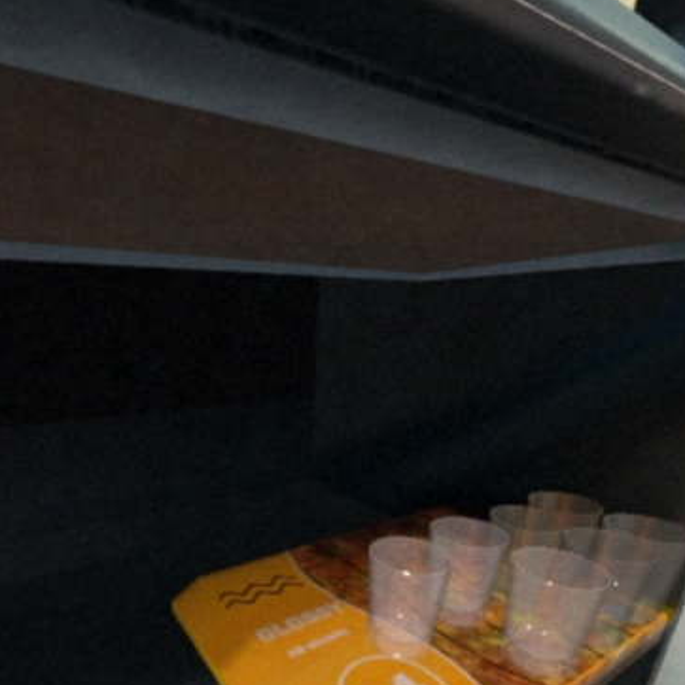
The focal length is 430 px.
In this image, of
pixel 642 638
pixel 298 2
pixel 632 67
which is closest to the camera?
pixel 298 2

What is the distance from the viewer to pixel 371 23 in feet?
0.28

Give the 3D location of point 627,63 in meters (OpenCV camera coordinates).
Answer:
(0.055, -0.052, 0.135)

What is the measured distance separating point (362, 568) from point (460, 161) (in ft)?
1.09

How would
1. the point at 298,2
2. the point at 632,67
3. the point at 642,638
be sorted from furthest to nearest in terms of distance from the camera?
the point at 642,638, the point at 632,67, the point at 298,2

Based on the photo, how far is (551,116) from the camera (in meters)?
0.12

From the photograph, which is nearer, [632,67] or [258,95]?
[258,95]

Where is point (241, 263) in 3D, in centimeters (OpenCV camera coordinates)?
(-8.9, -4.9, 35.9)

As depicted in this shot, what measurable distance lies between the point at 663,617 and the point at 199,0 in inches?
17.59

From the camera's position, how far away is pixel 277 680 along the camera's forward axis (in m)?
0.21

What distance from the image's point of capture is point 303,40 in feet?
0.26

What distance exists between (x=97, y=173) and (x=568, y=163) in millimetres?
138

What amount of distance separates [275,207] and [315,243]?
0.296ft

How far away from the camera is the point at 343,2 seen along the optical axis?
0.08 m

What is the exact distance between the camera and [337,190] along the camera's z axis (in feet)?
0.64

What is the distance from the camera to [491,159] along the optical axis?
0.13 metres

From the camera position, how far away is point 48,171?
0.496 ft

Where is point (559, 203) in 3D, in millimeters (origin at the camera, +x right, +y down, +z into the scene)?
(81, -46, 237)

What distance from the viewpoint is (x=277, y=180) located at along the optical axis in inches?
7.03

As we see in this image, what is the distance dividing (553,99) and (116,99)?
0.09 metres

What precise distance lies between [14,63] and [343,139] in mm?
62

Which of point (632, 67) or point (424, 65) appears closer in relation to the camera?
point (424, 65)

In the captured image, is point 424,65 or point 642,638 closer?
point 424,65
